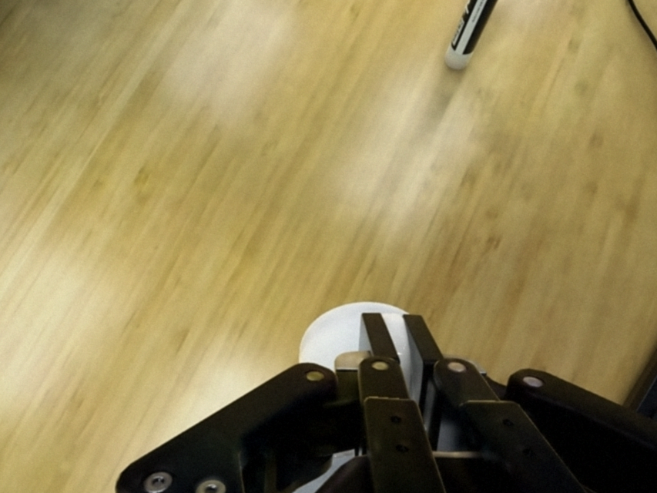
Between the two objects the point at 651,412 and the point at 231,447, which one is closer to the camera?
the point at 231,447

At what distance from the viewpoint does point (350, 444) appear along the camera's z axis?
12.1 centimetres

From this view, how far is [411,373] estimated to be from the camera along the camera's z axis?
148 mm

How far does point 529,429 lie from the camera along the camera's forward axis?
0.307 feet

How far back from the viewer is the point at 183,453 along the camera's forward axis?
3.44 inches

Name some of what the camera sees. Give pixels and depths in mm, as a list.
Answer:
- marker (483,5): 294 mm

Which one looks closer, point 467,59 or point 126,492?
point 126,492

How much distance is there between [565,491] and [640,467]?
1.35 inches

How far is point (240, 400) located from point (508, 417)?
59 millimetres

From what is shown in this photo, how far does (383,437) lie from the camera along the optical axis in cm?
8.9

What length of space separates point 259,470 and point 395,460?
36 millimetres

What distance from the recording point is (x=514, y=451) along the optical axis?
8.7cm

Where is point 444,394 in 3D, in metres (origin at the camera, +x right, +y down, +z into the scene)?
(0.029, 0.037, 0.116)

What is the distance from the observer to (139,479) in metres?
0.080

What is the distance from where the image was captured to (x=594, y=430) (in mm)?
106

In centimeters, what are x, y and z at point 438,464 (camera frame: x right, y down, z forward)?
(2.2, 4.4, 9.2)

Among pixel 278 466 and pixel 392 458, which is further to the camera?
pixel 278 466

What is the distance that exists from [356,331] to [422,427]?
11.0 centimetres
